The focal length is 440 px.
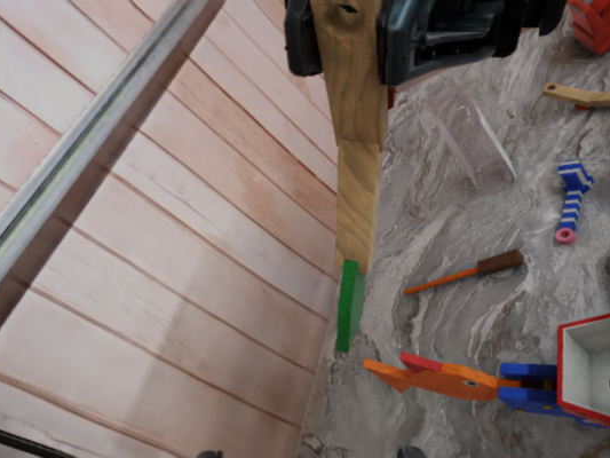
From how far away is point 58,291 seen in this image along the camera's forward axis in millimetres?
397

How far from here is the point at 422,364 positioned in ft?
1.093

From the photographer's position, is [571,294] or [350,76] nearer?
[350,76]

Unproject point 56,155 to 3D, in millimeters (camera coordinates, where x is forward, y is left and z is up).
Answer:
(374, 217, 65)

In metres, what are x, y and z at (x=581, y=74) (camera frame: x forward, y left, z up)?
(0.554, -0.335, 0.187)

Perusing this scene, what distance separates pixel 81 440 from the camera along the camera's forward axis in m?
0.382

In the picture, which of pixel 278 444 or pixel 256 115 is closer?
pixel 278 444

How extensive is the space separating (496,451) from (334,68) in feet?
1.224

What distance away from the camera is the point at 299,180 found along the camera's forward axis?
66.9 cm

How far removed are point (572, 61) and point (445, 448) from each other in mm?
494

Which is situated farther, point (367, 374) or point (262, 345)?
point (262, 345)

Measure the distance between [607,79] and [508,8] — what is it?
48.0cm

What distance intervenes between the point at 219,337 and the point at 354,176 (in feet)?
1.355

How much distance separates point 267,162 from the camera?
2.070ft

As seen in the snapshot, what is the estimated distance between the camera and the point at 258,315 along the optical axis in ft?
1.817

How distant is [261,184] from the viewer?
2.012 ft

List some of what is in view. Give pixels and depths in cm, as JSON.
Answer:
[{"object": "fish", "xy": [428, 373], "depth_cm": 34.0}, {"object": "brown orange rod", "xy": [485, 267], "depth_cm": 46.2}, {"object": "oar", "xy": [359, 88], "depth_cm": 11.2}, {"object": "clear plastic bottle", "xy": [448, 103], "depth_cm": 46.1}]

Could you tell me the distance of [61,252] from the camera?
1.333ft
